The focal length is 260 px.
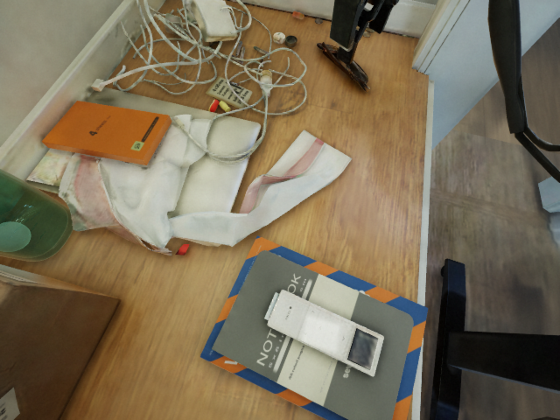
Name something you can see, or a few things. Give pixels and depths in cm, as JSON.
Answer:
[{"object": "orange box", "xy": [106, 133], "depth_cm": 41.0}, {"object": "book", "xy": [293, 397], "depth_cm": 29.3}, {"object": "white square charger", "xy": [209, 26], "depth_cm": 50.7}, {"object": "white cloth bag", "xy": [90, 197], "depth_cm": 36.7}, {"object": "white remote", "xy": [324, 330], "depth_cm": 30.2}]

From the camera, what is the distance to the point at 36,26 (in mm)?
378

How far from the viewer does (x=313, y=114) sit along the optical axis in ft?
1.610

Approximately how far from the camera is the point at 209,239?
356 millimetres

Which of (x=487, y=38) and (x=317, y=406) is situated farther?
(x=487, y=38)

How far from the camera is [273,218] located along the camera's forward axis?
384 mm

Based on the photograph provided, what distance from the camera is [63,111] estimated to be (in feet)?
1.426

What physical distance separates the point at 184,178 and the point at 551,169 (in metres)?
0.404

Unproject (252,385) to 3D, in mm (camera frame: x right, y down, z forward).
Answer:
(-33, 213, 321)

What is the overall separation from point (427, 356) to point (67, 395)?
1.122 m

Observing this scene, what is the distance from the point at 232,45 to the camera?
0.555m

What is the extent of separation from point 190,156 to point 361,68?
15.22 inches

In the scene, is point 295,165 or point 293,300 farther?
point 295,165

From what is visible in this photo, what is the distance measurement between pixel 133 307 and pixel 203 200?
17.0 cm

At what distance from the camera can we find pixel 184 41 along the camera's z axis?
554mm

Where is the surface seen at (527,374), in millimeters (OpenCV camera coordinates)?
(586, 389, 626)

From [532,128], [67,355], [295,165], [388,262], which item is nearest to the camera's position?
[67,355]

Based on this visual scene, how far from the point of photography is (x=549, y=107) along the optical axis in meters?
1.537
